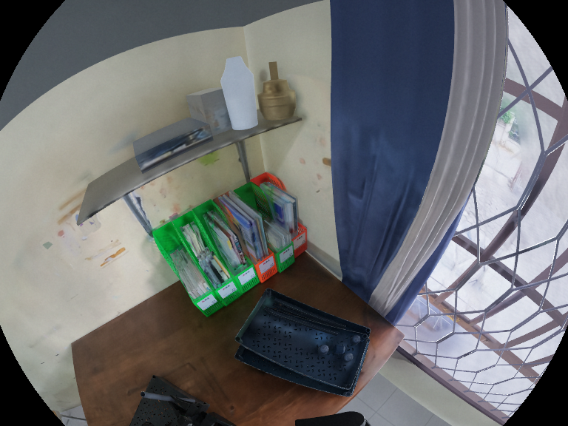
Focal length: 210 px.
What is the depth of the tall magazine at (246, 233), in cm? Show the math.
Real size ≈ 25.5 cm
Edge pixels: (229, 203), (260, 258)
Size in pixels = √((260 − 229)² + (258 − 203)²) = 63 px
Depth = focal length × real size ÷ size in pixels = 210 × 25.5 ÷ 63 = 85.0 cm
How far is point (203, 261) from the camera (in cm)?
83.8
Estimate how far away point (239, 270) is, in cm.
85.7
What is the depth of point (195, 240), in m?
0.798
